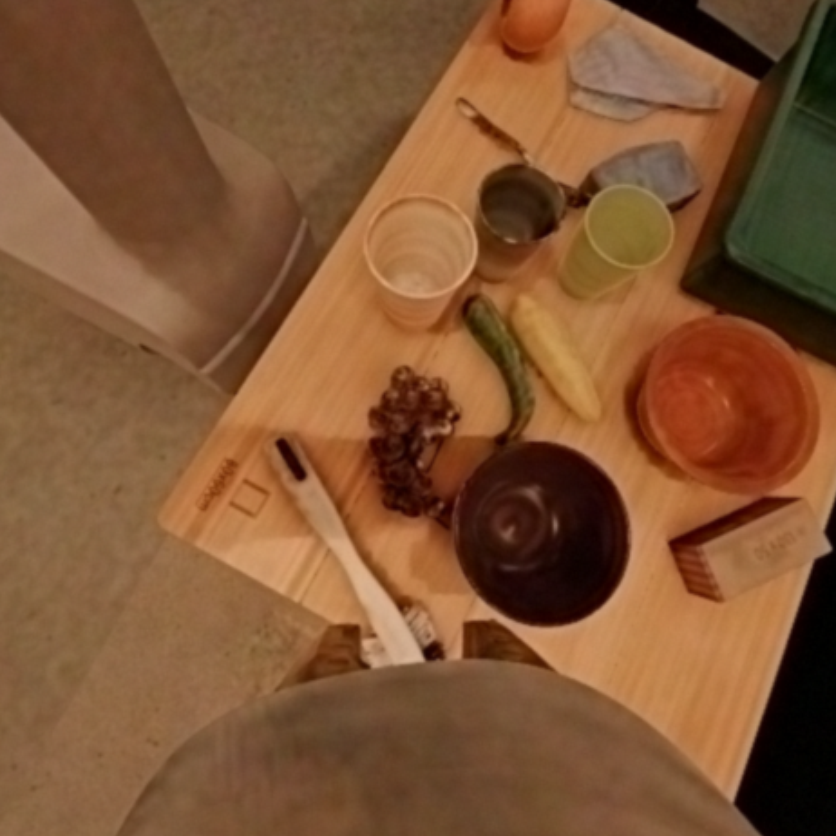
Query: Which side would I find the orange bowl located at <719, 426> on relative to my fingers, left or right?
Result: right
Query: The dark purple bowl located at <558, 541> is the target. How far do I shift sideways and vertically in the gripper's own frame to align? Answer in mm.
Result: right: 147 mm and up: 21 mm
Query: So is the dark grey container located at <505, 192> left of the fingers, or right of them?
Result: right
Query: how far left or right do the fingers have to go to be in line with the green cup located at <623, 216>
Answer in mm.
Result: right: 212 mm
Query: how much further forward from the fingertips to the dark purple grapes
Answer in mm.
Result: 137 mm
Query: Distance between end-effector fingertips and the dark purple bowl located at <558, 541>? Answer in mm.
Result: 214 mm
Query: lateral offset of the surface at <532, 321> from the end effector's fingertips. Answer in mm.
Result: right: 123 mm
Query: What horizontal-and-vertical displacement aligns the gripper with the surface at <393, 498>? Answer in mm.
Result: left: 10 mm and up: 62 mm
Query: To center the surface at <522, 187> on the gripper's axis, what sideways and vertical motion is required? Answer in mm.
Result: right: 110 mm and up: 349 mm
